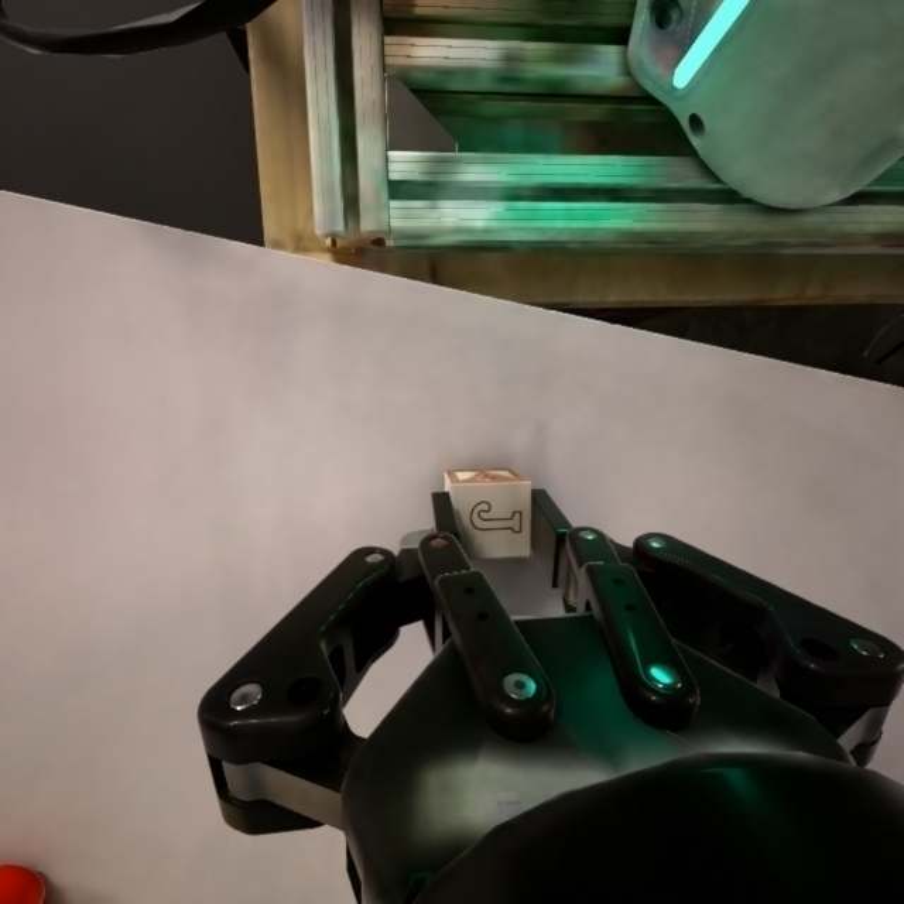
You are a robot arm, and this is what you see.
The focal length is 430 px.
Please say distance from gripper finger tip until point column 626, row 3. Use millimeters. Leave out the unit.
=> 262
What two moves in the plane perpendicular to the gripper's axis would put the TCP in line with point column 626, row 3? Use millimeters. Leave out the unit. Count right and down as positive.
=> 83, -224
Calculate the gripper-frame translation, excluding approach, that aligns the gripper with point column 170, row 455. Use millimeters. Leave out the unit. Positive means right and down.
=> -128, -22
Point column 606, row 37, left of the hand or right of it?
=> right
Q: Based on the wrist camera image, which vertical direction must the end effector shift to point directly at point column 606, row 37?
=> up
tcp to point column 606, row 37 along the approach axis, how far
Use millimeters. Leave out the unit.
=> 115
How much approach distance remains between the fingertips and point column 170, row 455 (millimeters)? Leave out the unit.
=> 22
